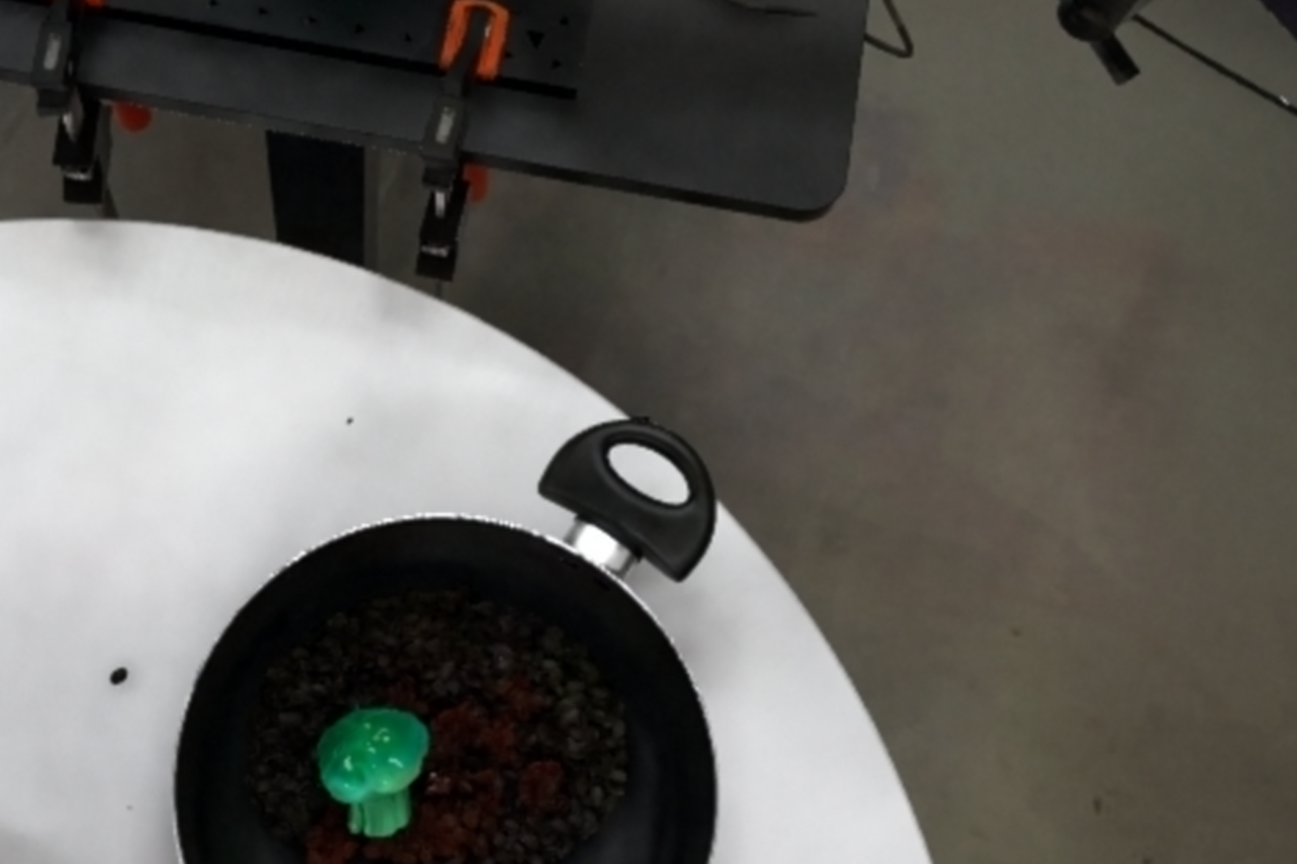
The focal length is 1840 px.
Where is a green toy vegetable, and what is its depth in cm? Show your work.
Pixel: (393, 752)
Opposite edges: (364, 816), (391, 712)
Size in the image = √((391 − 364)² + (816 − 712)²) = 107 px
True size ≈ 5.3 cm
Depth = focal length × true size ÷ size in the image = 1840 × 5.3 ÷ 107 = 91.1 cm
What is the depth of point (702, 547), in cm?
85.1
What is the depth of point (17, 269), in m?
1.00
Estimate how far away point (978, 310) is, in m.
1.78
